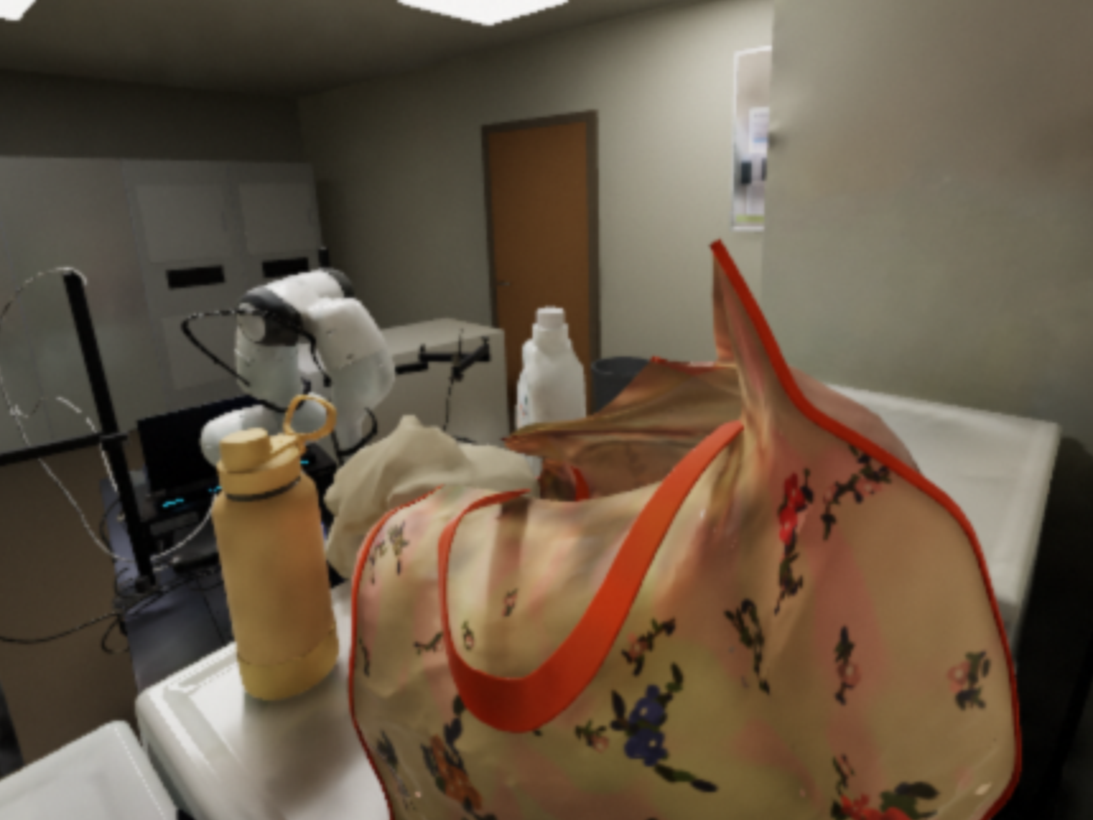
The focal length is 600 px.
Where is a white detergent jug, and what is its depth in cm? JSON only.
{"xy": [564, 380], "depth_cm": 91.4}
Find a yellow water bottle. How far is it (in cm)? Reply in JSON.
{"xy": [250, 530], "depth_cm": 54.0}
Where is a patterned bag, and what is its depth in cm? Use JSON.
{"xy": [712, 604], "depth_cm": 32.2}
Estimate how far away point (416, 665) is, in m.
0.422
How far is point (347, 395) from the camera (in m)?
1.039
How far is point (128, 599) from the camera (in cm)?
132.0
